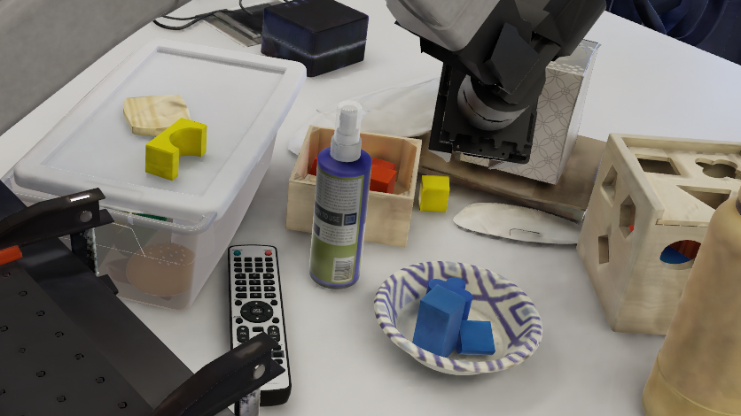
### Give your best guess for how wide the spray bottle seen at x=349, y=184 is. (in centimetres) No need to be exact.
Roughly 5 centimeters.

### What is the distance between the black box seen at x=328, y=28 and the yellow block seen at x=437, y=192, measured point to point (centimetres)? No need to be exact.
They're about 38 centimeters apart.

